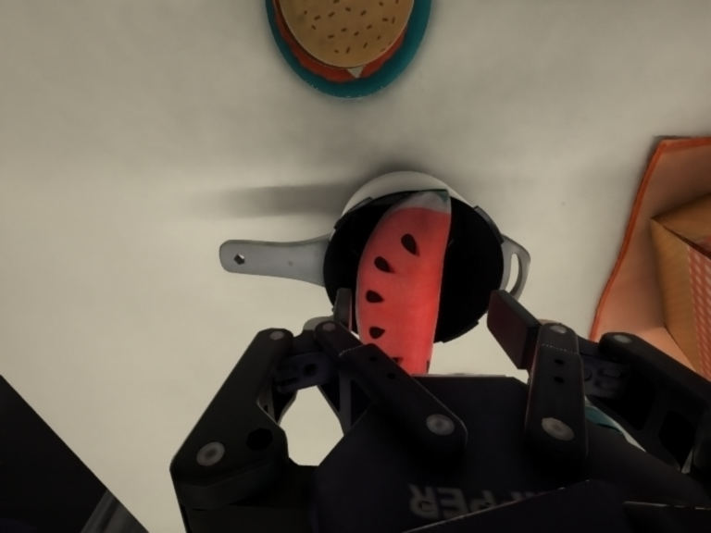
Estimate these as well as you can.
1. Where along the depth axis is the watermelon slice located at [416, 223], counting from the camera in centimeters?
about 17.3 cm
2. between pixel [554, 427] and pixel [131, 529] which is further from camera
pixel [131, 529]
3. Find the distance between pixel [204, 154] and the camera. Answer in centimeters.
about 24.7 cm
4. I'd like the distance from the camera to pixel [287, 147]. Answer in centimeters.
about 24.4 cm
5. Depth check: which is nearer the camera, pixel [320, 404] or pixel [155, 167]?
pixel [155, 167]
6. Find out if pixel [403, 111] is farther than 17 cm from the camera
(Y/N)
Y
